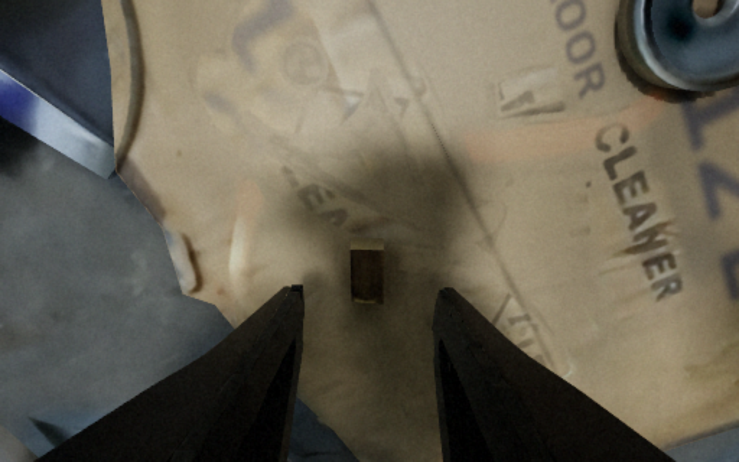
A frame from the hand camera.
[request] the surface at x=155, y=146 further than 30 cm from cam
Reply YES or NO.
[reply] NO
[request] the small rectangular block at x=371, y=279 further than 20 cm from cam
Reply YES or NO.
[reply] NO
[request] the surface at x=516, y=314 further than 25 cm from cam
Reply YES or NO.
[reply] NO
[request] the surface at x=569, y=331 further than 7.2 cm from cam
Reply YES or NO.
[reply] YES
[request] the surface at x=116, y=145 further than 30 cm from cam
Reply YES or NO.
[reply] NO
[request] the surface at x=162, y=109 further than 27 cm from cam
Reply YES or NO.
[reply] NO
